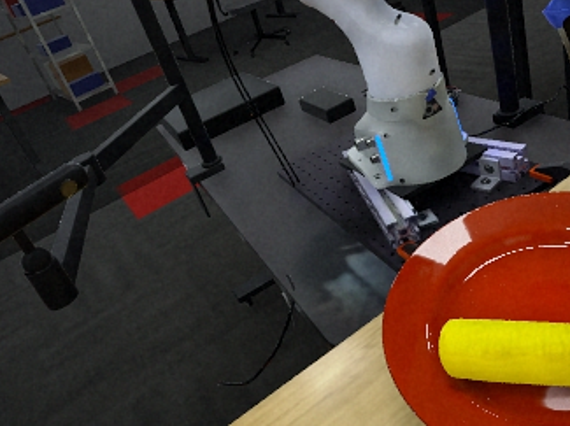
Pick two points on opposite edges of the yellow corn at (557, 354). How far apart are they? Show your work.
True span ≈ 4.1 cm
Edges: (556, 385), (559, 322)
Apparent span = √((559 − 556)² + (385 − 322)²) = 63 px
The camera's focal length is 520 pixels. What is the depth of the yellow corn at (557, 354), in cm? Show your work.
Depth = focal length × true span / apparent span = 520 × 4.1 / 63 = 33.8 cm
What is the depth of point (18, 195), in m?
0.52
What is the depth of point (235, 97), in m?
1.48
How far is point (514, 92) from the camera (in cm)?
96.1
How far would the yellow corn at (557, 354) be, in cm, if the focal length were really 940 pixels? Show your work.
Depth = focal length × true span / apparent span = 940 × 4.1 / 63 = 61.2 cm
